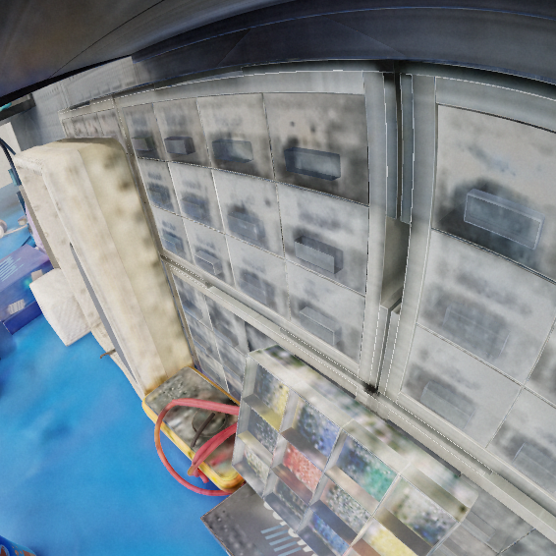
The spot at <214, 419> has a depth from the camera of 0.383 meters.
The spot at <72, 277> has a depth from the camera of 0.539 meters.
Of the clear assortment box @ <377, 533> and the spot at <126, 92>, the camera is closer to the clear assortment box @ <377, 533>.
